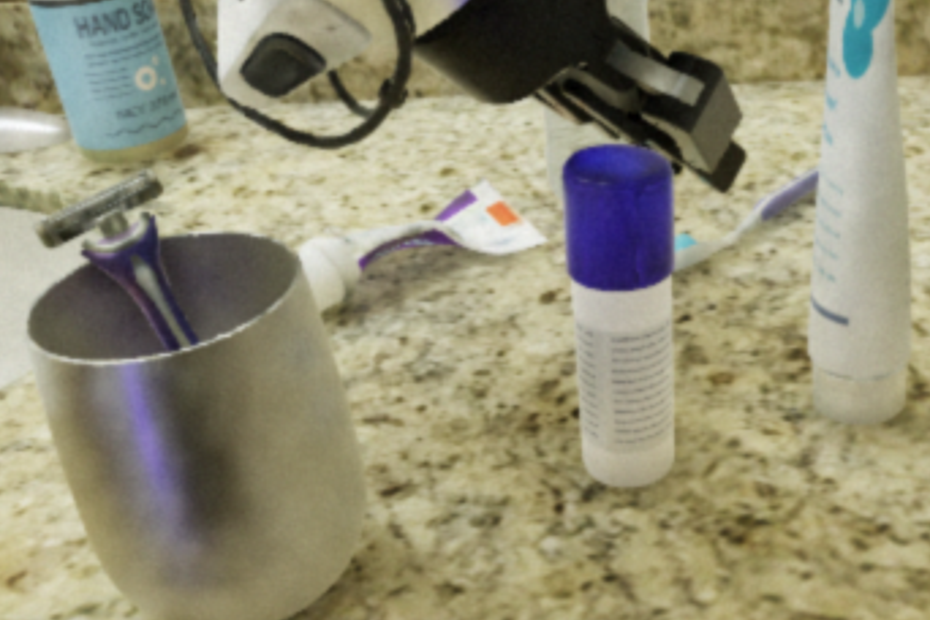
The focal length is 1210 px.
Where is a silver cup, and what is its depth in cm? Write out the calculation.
Location: (270, 515)
Endpoints: (65, 480), (342, 388)
Apparent size = sqrt((342 - 65)^2 + (480 - 388)^2) = 292 px
Actual size: about 8.1 cm
Distance from the camera = focal length * actual size / apparent size = 1210 * 8.1 / 292 = 33.6 cm
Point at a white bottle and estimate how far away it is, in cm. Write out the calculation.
Location: (610, 411)
Endpoints: (576, 383), (674, 380)
Apparent size = sqrt((674 - 576)^2 + (383 - 380)^2) = 98 px
Actual size: about 3.3 cm
Distance from the camera = focal length * actual size / apparent size = 1210 * 3.3 / 98 = 40.7 cm
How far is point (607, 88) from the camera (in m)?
0.45
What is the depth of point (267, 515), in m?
0.35
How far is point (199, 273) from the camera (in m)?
0.39
